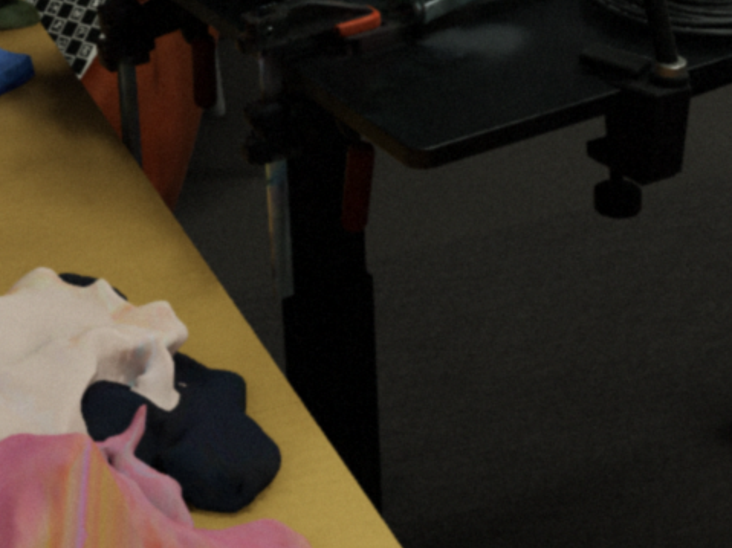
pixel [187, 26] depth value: 1.83 metres
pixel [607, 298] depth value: 3.02 metres
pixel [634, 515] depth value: 2.59 metres
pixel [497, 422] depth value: 2.77 metres
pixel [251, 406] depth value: 1.49 metres
